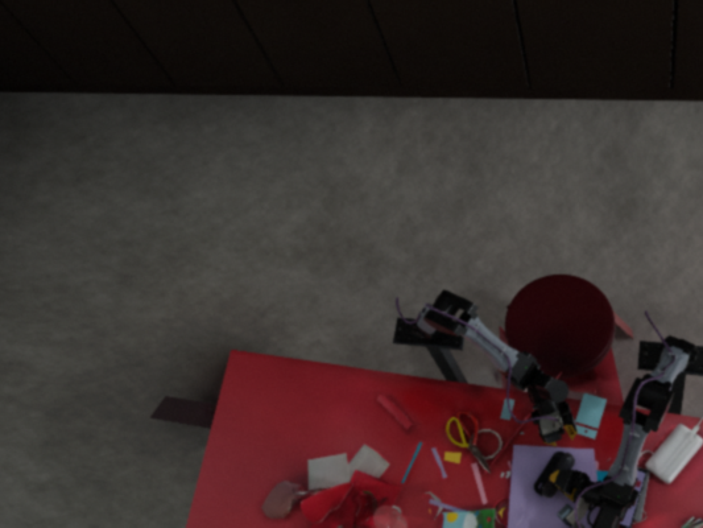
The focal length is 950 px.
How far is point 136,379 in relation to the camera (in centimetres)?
387.7

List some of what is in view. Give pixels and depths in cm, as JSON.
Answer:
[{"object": "white power bank", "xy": [668, 469], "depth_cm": 246.2}, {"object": "folded red sheet", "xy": [344, 499], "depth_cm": 268.1}, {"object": "light blue paper card", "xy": [594, 411], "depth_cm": 260.2}, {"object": "white paper sheet", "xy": [329, 466], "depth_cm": 274.0}, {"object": "flat red paper", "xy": [368, 483], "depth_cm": 267.9}]

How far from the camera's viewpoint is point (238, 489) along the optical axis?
2790mm

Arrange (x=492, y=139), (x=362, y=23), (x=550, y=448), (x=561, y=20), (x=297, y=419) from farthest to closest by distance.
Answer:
(x=492, y=139), (x=362, y=23), (x=561, y=20), (x=297, y=419), (x=550, y=448)

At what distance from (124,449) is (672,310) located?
7.078 ft

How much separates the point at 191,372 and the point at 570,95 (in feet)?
6.22

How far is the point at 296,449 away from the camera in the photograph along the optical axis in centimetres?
279.2

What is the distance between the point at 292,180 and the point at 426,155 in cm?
59.1

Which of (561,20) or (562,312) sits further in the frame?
(561,20)

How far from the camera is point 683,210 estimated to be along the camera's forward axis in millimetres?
3541

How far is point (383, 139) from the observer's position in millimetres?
4034

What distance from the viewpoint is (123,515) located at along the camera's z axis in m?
3.64

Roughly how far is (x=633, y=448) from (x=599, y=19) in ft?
5.63

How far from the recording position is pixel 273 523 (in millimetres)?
2718

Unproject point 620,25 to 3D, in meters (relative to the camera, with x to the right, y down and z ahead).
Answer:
(0.950, -0.841, 3.356)

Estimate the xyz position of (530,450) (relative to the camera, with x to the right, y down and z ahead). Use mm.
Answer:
(491, 511, 2601)

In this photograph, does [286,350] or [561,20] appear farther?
[286,350]

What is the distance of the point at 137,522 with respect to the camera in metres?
3.62
